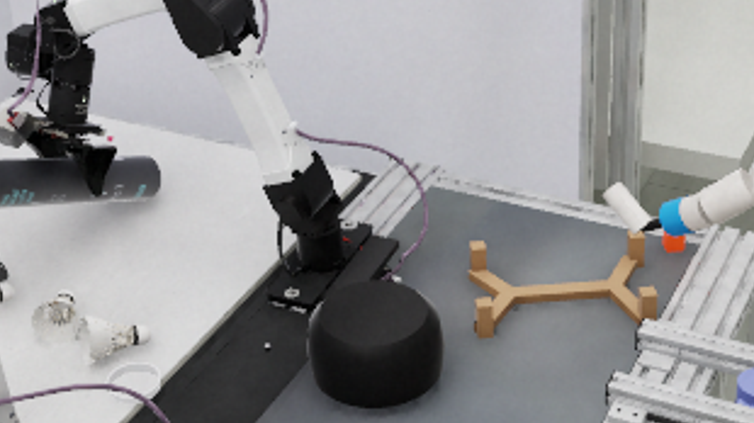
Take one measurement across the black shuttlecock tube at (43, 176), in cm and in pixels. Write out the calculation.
Physical span ≈ 6.7 cm
Edges: (43, 158), (45, 206)
Apparent span = √((45 - 43)² + (206 - 158)²) = 48 px
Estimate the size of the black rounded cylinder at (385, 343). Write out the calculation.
Physical span ≈ 16.6 cm
Edges: (307, 343), (444, 343)
Apparent span = 444 - 307 = 137 px
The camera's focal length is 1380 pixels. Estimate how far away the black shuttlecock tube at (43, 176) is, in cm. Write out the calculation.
Depth = focal length × physical span / apparent span = 1380 × 6.7 / 48 = 192.6 cm
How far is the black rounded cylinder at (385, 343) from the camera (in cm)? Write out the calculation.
Depth = focal length × physical span / apparent span = 1380 × 16.6 / 137 = 167.2 cm
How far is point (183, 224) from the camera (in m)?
2.05
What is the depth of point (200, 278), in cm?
192.6
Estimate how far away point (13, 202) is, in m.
1.87
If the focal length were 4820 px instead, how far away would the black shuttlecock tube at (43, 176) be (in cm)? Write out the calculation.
Depth = focal length × physical span / apparent span = 4820 × 6.7 / 48 = 672.8 cm
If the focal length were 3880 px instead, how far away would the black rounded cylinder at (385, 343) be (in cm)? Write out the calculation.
Depth = focal length × physical span / apparent span = 3880 × 16.6 / 137 = 470.1 cm
